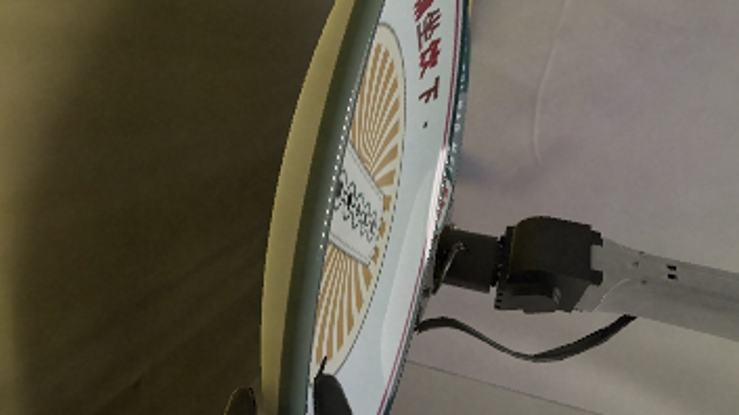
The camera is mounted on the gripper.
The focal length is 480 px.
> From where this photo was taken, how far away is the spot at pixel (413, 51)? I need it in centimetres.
The camera is 18.4cm from the spot at pixel (413, 51).
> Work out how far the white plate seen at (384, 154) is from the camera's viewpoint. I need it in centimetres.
The white plate seen at (384, 154) sits about 19.1cm away.
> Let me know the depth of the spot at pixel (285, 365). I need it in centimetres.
It's 7.2cm away.
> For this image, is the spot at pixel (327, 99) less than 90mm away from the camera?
yes
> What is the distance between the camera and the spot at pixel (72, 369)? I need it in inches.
Approximately 3.6in.
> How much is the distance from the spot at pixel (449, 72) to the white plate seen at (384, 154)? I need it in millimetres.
I'd say 54mm.
